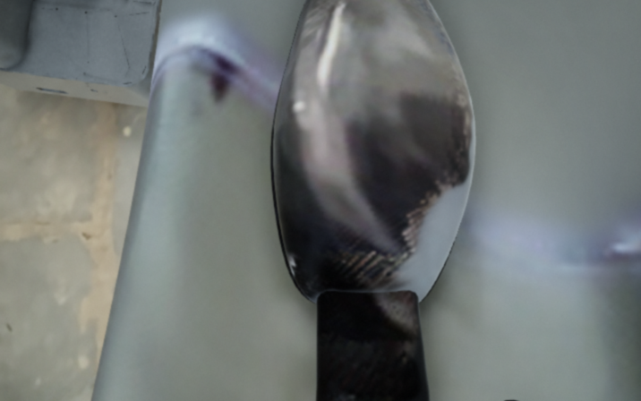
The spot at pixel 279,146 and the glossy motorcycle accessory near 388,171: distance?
1 inch

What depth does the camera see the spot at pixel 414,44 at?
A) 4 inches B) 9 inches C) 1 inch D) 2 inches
A

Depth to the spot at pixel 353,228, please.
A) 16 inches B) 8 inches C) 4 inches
C

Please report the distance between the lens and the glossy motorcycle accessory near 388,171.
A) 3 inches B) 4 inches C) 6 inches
B

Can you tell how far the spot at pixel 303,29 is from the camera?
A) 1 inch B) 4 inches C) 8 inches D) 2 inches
B

